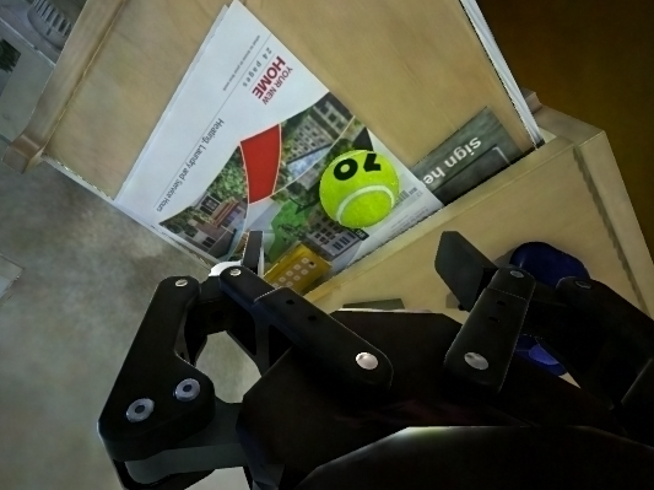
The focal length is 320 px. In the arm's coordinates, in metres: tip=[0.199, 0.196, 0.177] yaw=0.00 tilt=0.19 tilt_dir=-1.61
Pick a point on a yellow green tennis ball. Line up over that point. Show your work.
Yellow green tennis ball: pixel (371, 176)
Spot straight below the gripper: (325, 140)
Offset right in the picture ~ 0.032 m
Offset up in the picture ~ -0.007 m
Picture right, in the arm's axes = (cos(yaw), sin(yaw)) = (cos(0.00), sin(0.00)) = (1.000, 0.000)
Picture up, in the arm's axes = (-sin(yaw), cos(yaw)) = (0.000, 1.000)
Move = offset right * picture right + offset up * picture up = 0.032 * (1.000, 0.000) + (-0.007) * (0.000, 1.000) = (0.032, -0.007) m
Target = tip + move = (0.199, 0.196) + (0.032, -0.007) = (0.231, 0.189) m
Distance to move = sqrt(0.032**2 + (-0.007)**2) = 0.033 m
Lined up before the move (within 0.02 m)? 0.033 >= 0.02, so no
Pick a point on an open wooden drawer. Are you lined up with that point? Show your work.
Open wooden drawer: pixel (436, 55)
Spot straight below the gripper: (325, 140)
Offset right in the picture ~ 0.081 m
Offset up in the picture ~ 0.065 m
Picture right, in the arm's axes = (cos(yaw), sin(yaw)) = (cos(0.00), sin(0.00)) = (1.000, 0.000)
Picture up, in the arm's axes = (-sin(yaw), cos(yaw)) = (0.000, 1.000)
Move = offset right * picture right + offset up * picture up = 0.081 * (1.000, 0.000) + 0.065 * (0.000, 1.000) = (0.081, 0.065) m
Target = tip + move = (0.199, 0.196) + (0.081, 0.065) = (0.280, 0.261) m
Distance to move = sqrt(0.081**2 + 0.065**2) = 0.104 m
Lined up (within 0.02 m)? 0.104 >= 0.02, so no
